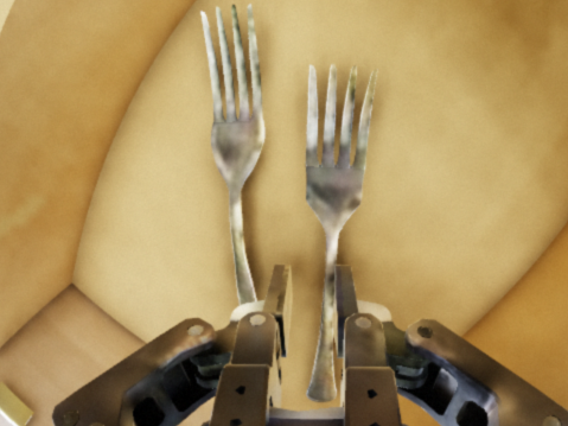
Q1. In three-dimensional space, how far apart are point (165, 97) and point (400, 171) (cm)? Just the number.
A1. 12

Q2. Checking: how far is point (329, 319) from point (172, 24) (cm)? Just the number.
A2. 16

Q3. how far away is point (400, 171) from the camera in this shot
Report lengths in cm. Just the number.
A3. 12

